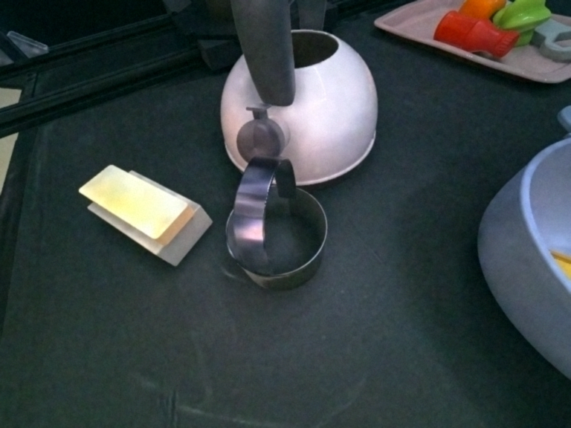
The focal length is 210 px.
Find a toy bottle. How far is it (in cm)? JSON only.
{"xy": [473, 33], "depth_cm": 21.8}
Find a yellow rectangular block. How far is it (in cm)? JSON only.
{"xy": [163, 210], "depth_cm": 12.0}
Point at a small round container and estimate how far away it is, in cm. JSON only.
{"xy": [247, 198], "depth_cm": 7.2}
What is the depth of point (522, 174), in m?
0.087
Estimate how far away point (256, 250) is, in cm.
7.8
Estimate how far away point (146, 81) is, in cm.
26.5
